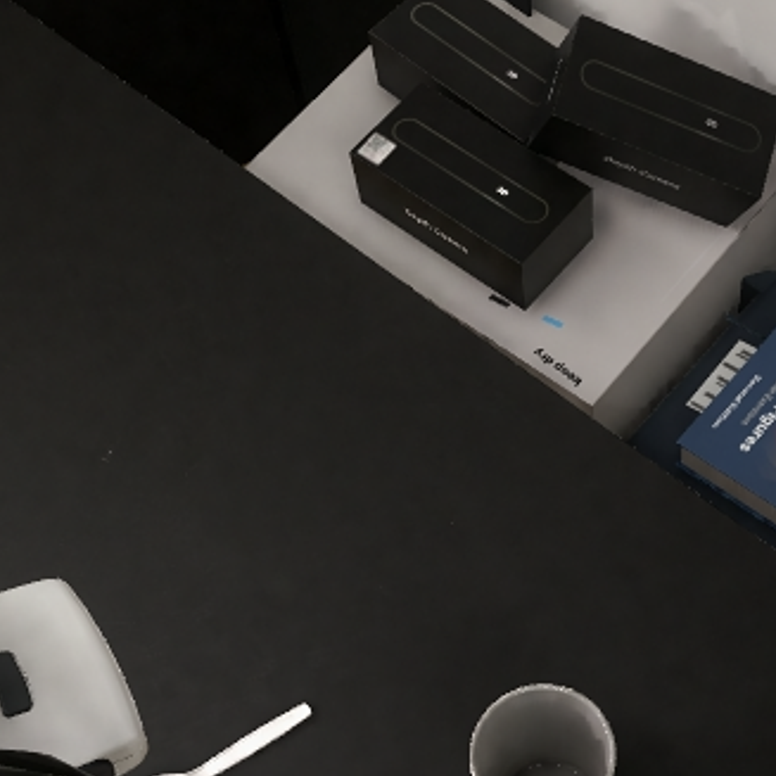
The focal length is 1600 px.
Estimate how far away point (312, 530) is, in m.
1.14
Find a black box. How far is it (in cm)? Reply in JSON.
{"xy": [599, 79], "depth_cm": 138.1}
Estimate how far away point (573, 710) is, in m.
0.96
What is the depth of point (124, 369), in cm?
120.7
